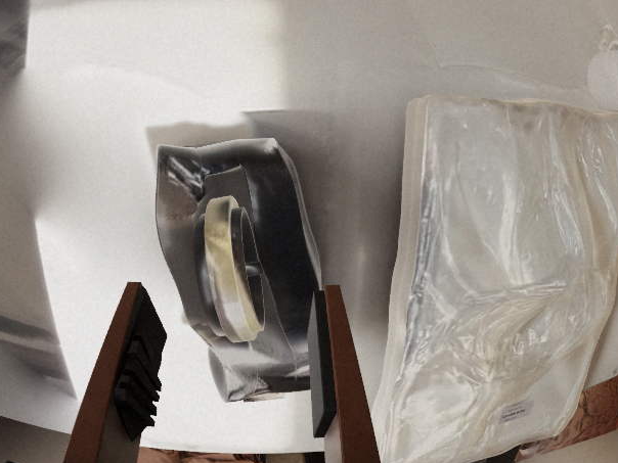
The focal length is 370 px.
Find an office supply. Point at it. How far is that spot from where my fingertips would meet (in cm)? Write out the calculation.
Where the fingertips would meet: at (233, 314), depth ≈ 10.8 cm
Office supply: at (230, 292), depth ≈ 17.3 cm
Forward = object depth − fingertip depth = 17.3 − 10.8 = 6.5 cm
Right of the fingertips ≈ -0.8 cm
Down from the fingertips ≈ 0.9 cm
Total distance = √(forward² + right² + down²) = √(6.5² + (-0.8)² + 0.9²) = 6.6 cm
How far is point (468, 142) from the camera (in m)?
0.228
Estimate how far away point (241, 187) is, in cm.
25.9
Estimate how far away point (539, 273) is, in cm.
23.3
